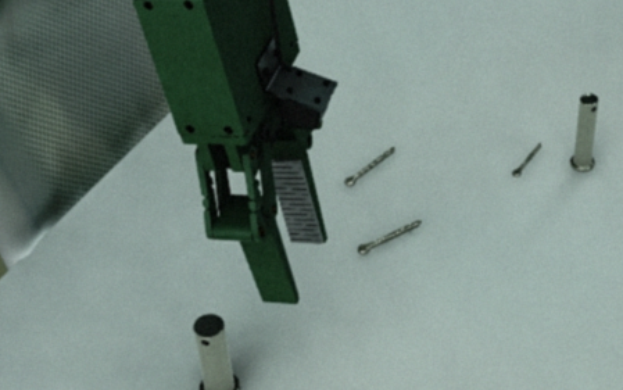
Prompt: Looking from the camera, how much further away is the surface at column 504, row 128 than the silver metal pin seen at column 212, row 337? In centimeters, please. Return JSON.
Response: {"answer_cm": 21.7}

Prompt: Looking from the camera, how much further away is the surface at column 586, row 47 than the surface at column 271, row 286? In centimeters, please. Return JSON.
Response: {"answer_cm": 29.4}

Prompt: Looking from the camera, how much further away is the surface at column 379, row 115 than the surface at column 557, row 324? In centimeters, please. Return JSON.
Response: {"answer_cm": 16.2}

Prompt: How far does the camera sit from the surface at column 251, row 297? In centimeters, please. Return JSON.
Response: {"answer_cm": 95.0}

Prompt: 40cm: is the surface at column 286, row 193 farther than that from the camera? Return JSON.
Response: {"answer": true}

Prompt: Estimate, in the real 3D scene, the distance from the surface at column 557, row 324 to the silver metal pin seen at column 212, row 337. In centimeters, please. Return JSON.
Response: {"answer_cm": 23.7}

